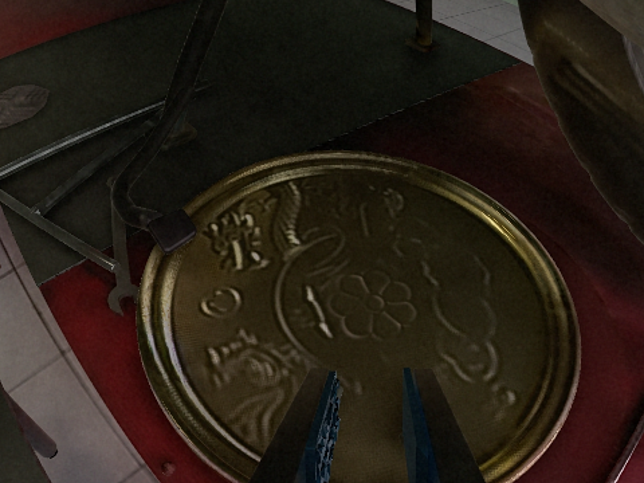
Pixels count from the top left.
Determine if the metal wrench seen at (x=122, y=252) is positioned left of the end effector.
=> Yes
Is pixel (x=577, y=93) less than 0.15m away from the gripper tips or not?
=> No
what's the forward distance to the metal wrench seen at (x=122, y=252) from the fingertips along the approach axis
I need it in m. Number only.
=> 0.138
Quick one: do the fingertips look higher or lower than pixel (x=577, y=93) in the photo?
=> Lower
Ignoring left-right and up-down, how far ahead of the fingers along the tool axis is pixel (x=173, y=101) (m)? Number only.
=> 0.204
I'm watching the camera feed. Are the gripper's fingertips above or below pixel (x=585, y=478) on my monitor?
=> Above
